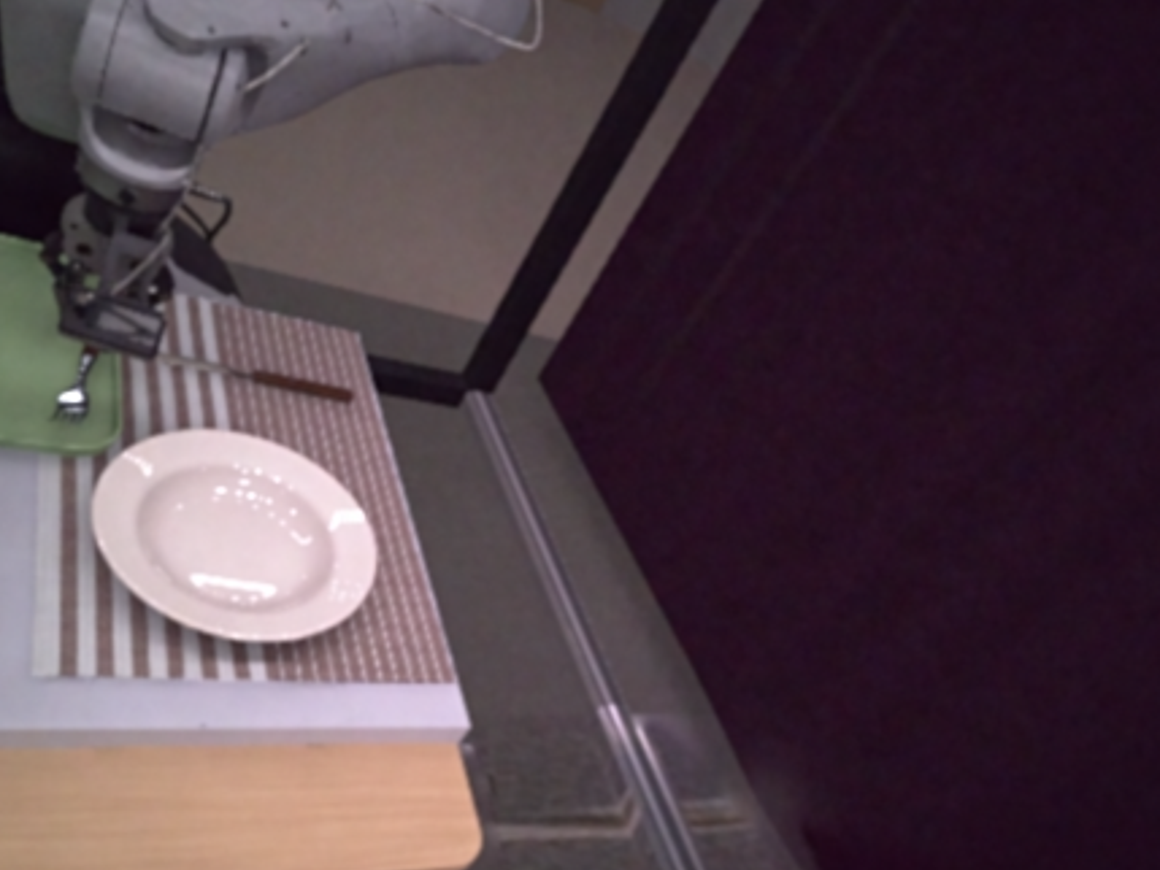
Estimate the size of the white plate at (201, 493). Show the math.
True size ≈ 21.3 cm
Edges: (94, 489), (373, 581)
Size in the image = √((373 − 94)² + (581 − 489)²) = 294 px
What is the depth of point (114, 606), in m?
0.71
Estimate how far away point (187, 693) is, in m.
0.70
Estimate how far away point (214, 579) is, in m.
0.76
